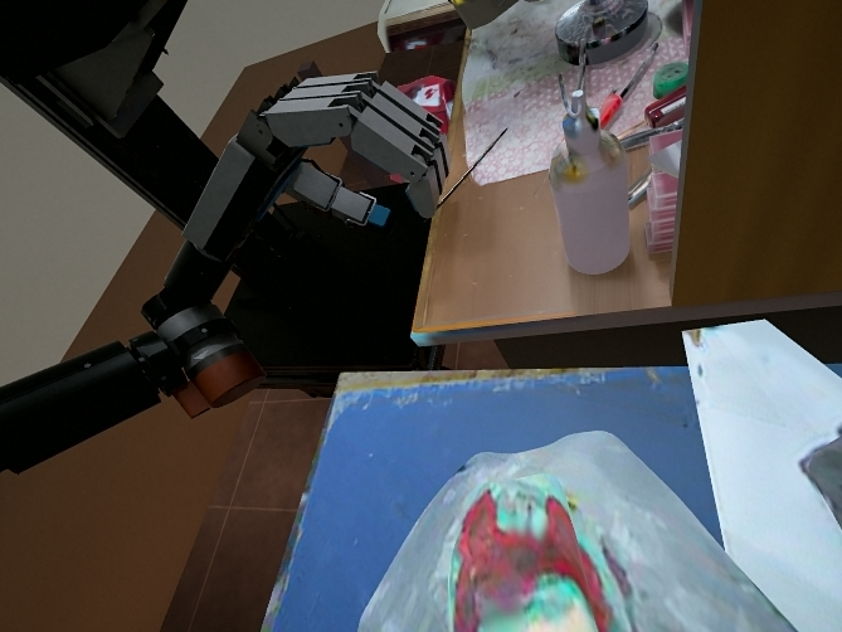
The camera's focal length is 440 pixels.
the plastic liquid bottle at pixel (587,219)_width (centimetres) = 5
